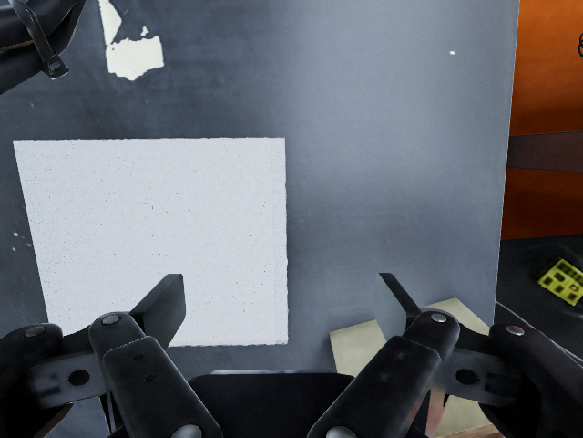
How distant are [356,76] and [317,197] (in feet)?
0.379

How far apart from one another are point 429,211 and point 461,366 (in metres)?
0.238

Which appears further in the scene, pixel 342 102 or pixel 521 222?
pixel 521 222

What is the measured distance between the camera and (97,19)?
0.874 feet

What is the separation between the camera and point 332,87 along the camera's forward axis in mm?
279

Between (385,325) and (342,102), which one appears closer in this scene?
(385,325)

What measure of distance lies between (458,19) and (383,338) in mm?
296

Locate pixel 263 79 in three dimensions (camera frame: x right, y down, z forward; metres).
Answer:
(-0.025, -0.126, 0.277)

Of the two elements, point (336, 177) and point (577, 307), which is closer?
point (336, 177)

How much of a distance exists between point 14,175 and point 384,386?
37.7 cm

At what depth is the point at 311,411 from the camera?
64mm

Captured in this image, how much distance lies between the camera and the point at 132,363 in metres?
0.069

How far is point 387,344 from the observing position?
0.075 meters

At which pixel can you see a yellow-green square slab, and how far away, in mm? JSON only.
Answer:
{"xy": [563, 286], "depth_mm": 1084}

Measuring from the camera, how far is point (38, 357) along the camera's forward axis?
0.268ft

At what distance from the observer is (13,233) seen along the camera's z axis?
0.307m

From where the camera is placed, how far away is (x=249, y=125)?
11.25 inches

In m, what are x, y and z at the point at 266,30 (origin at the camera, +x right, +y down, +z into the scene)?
(-0.022, -0.165, 0.269)
